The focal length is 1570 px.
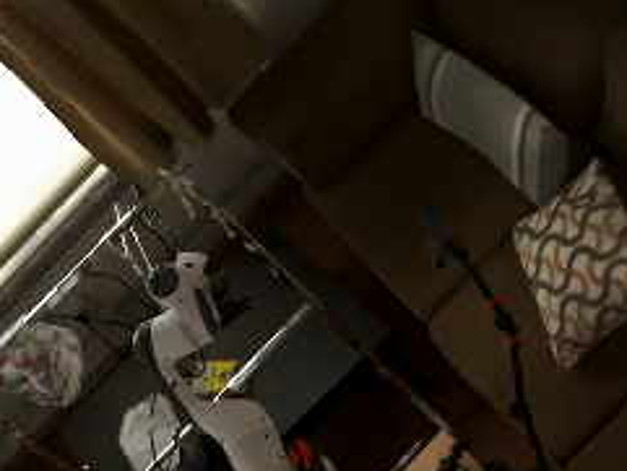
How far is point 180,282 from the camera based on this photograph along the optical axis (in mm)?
3142

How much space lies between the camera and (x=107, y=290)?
505.6 centimetres

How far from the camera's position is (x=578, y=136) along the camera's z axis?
14.513 feet

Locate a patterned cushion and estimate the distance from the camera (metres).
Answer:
(568,253), 4.039 metres

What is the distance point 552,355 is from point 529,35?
852mm

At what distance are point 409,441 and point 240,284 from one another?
2.275ft

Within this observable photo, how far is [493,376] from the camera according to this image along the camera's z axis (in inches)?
166.98

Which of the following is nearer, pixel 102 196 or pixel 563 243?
pixel 563 243

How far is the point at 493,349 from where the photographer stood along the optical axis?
426.7 centimetres

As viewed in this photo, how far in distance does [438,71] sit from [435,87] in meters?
0.047

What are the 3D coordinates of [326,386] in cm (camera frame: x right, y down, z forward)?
(3.6, 42.2, 441.3)

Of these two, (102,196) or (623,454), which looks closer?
(623,454)

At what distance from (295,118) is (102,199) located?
65.8cm

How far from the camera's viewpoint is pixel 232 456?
10.231 ft

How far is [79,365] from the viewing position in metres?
3.547

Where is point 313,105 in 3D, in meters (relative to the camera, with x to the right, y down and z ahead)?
(0.000, -0.374, 4.519)

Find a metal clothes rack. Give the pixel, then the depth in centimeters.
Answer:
(290, 279), 391.0 centimeters

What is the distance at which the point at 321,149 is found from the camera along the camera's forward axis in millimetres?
4569

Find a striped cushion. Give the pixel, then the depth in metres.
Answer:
(456,81), 4.413 metres

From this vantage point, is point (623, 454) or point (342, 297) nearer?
point (623, 454)

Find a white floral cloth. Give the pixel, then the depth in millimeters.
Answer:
[37, 352], 3431 millimeters
